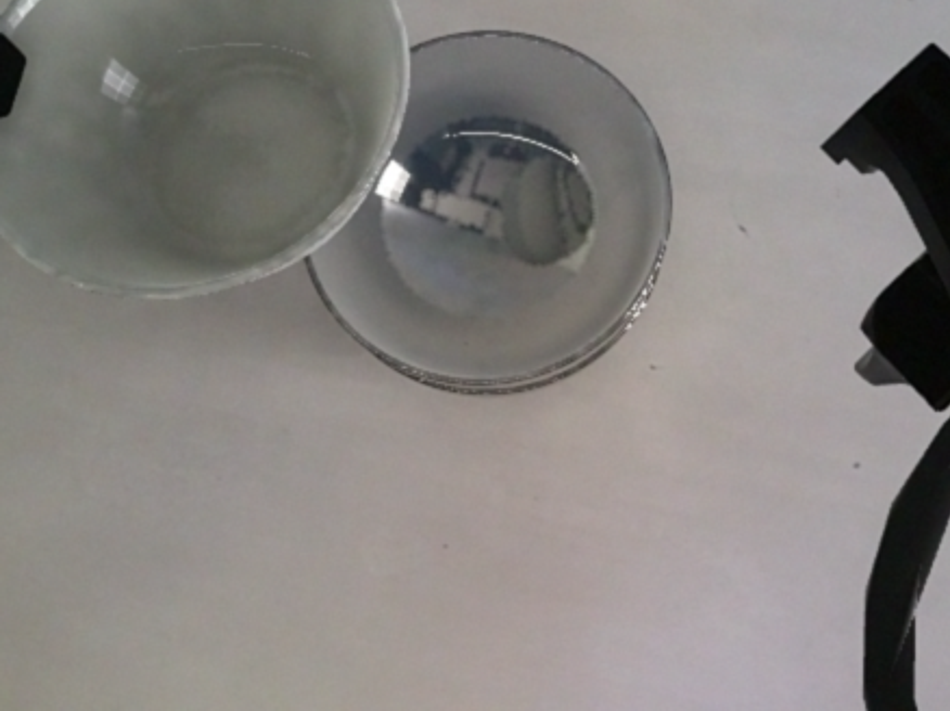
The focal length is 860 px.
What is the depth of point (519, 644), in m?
0.367
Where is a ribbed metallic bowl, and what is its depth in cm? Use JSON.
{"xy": [482, 276], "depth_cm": 37.7}
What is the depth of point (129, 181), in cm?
29.2
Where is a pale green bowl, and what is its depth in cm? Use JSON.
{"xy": [194, 76], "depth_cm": 30.4}
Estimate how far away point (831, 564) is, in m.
0.374
